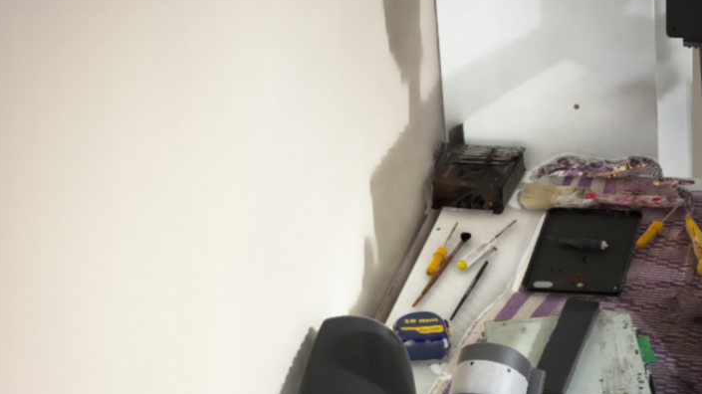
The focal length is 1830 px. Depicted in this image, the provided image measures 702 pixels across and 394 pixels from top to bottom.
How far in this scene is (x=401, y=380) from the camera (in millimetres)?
1853

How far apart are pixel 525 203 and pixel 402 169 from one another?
0.604 ft

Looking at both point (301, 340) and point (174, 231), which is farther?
point (301, 340)

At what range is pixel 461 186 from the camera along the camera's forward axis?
238.2 cm

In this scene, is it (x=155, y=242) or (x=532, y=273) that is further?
(x=532, y=273)

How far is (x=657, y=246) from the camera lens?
89.00 inches

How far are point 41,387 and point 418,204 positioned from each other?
3.566ft

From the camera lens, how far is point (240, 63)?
1.714 m

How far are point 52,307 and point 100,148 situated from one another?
14.0 centimetres

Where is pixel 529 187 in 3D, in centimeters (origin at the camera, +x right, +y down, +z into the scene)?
(23.3, -1.2, 239.5)

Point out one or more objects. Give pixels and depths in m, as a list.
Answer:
- black tray [610,259]: 2.237 m
- dark slatted box [472,178]: 2.396 m
- wide paint stained brush [537,197]: 2.376 m

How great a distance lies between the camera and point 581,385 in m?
1.922

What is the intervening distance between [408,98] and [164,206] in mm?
793

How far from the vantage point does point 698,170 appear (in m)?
2.914

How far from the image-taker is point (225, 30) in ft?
5.485

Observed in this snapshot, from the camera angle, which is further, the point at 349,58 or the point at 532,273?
the point at 532,273

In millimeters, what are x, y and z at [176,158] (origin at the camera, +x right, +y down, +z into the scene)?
(-150, -33, 1576)

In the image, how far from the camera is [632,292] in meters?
2.170
